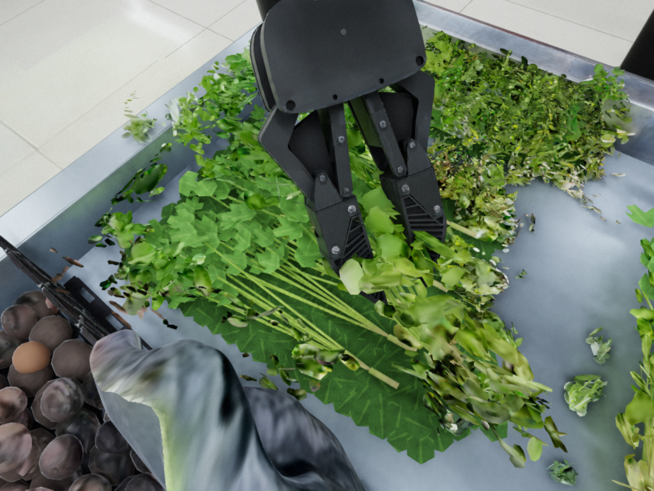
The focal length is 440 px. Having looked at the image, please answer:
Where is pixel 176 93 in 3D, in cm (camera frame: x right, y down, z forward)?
(-15.7, -15.8, 45.7)

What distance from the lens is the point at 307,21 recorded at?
193mm

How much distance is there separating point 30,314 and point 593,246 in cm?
49.4

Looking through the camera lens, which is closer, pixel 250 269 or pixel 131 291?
pixel 131 291

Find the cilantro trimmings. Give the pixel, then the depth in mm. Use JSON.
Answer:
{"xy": [564, 126], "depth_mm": 411}

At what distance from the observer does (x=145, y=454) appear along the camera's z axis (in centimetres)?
19.0

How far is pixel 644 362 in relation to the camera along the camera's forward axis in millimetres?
306

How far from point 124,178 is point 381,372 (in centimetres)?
29.9

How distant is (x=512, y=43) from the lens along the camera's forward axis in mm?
464

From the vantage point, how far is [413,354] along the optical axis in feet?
0.714

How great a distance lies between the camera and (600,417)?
0.326m

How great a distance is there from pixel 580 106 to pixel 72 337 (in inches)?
19.71

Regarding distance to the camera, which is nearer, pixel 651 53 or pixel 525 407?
pixel 525 407

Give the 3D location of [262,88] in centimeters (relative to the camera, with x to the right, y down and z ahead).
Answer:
(-3.4, -8.3, 23.2)

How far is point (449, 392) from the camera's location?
8.01 inches

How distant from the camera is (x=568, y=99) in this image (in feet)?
1.391

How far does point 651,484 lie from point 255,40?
0.357 metres

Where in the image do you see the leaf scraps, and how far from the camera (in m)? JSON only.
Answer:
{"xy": [603, 354], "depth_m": 0.342}

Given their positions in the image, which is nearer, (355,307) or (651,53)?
(355,307)

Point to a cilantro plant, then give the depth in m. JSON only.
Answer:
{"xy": [441, 328], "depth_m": 0.221}
